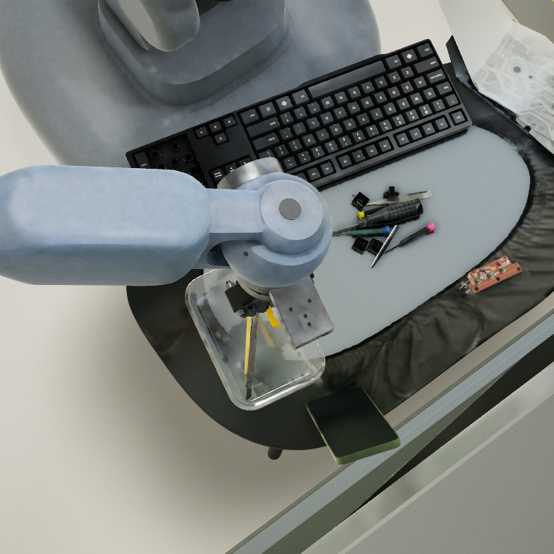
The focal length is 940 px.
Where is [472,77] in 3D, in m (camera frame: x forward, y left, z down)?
(1.230, -0.255, -0.260)

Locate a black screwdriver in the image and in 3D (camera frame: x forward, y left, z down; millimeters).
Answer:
(416, 208), at (1180, -174, -85)

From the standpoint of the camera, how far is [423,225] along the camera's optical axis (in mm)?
1197

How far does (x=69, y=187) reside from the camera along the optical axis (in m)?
0.71

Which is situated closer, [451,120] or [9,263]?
[9,263]

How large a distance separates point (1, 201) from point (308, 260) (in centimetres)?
24.5

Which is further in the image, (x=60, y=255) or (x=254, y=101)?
(x=254, y=101)

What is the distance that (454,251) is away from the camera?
1191mm

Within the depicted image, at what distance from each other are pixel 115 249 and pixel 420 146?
614 millimetres

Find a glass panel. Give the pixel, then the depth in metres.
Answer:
(441,407), 1.154 metres

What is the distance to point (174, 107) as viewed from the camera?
1.40 metres

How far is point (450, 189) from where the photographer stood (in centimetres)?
121.0

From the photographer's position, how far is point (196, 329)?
1.15 metres

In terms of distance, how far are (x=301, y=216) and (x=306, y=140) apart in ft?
1.50

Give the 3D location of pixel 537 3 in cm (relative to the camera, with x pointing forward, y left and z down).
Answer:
(165.0, -45.6, -47.7)

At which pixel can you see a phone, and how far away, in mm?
[350, 442], 1001 mm

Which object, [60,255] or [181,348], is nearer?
[60,255]

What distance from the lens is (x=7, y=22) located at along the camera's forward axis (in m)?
1.45

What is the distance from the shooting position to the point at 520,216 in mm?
1205

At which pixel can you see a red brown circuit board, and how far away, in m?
(495, 270), 1.178 m

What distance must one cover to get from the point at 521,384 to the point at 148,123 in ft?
2.14
